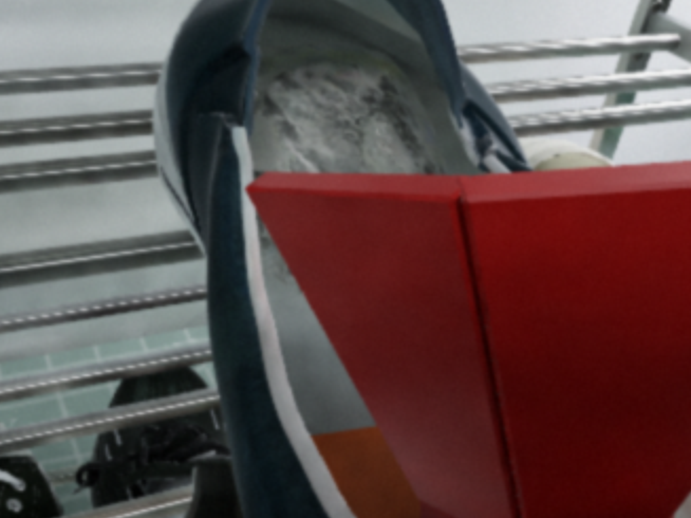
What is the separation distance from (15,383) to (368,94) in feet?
0.961

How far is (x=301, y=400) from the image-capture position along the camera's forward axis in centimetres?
14.6

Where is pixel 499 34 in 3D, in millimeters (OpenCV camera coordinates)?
(140, -209, 783)

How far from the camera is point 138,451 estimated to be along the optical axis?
460 mm

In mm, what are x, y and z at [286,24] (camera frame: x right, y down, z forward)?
(-22, -81, 277)

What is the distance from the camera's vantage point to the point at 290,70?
0.622 feet

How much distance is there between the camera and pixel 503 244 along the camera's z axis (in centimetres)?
5.2

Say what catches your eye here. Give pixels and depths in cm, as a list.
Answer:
- heel guide (548,419): 6.2 cm

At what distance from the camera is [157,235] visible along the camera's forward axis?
0.270 metres

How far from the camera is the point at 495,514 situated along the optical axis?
0.072m

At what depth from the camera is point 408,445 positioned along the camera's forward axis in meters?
0.076

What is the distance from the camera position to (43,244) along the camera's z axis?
66.4 cm

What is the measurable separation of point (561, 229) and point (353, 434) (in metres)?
0.089

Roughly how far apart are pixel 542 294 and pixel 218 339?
6.1 cm
